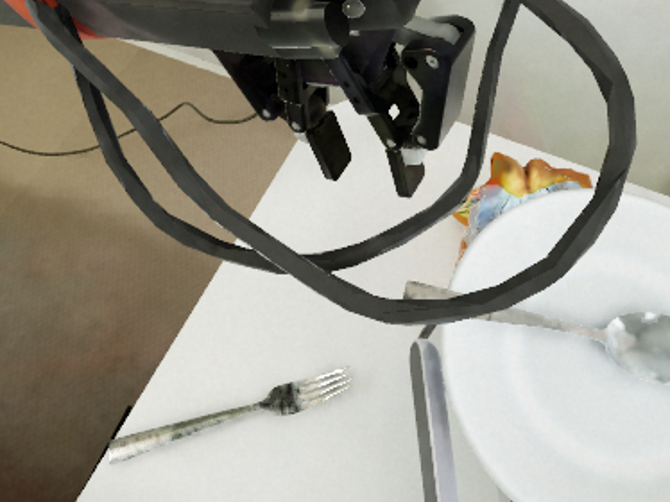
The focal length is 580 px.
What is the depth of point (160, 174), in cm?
145.7
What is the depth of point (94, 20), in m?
0.165
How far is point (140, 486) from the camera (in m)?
0.458
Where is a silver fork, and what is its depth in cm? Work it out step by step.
Position in the image: (131, 447)
Opposite edges: (109, 448), (345, 383)
Apparent size = sqrt((345 - 109)^2 + (448 - 383)^2) = 245 px
Actual size ≈ 19.7 cm
Depth = focal length * actual size / apparent size = 580 * 19.7 / 245 = 46.6 cm
